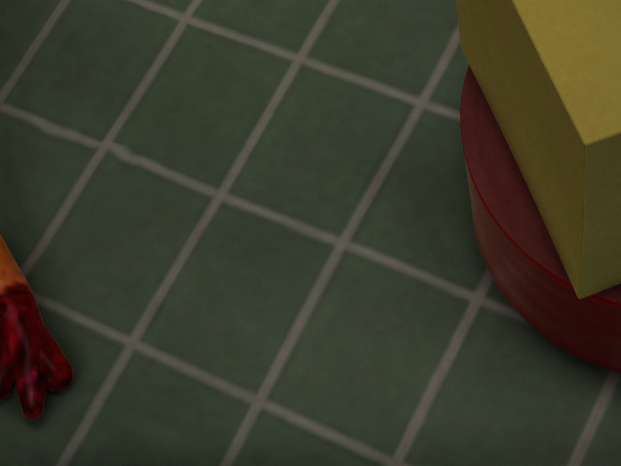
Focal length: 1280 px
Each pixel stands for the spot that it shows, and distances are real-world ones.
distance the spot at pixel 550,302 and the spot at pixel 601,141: 86 mm
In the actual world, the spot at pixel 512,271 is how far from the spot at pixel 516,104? 51 mm
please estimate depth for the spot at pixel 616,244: 258 mm
